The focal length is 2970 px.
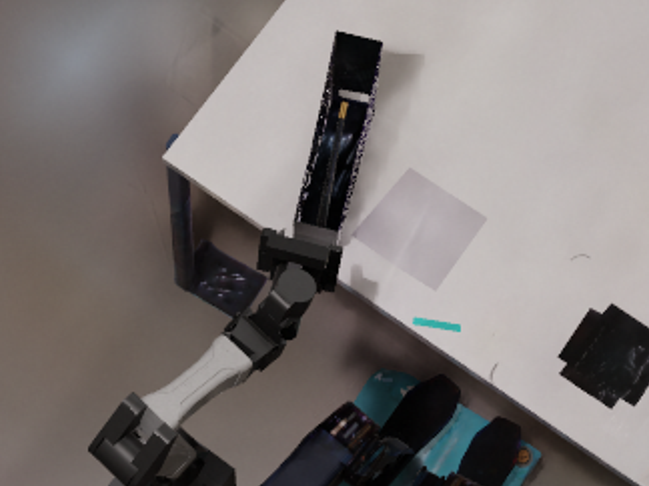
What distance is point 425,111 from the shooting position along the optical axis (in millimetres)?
4763

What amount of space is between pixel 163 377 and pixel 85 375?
0.142m

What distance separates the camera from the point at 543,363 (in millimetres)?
4639

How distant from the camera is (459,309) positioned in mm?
4664

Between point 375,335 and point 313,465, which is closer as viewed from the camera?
point 313,465

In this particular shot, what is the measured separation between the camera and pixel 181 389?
420.9 cm

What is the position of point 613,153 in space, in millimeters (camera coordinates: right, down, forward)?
(461, -144, 4746)

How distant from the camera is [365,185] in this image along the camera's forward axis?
15.499ft

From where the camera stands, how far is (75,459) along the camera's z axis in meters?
5.357

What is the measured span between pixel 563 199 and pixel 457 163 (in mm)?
178

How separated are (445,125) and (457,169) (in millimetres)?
77

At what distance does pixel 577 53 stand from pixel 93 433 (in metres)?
1.199

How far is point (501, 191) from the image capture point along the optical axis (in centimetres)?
472.4

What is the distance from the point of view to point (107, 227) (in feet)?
18.018

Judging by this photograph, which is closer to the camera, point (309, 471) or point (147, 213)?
point (309, 471)

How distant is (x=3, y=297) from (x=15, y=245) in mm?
102

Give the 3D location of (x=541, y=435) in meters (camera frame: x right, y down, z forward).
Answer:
(0.393, 0.348, 5.383)

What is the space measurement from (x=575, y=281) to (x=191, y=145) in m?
0.648

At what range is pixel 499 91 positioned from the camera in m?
4.776

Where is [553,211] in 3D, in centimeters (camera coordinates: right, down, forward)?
(36.3, -5.1, 471.5)

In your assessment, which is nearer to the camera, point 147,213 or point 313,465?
point 313,465
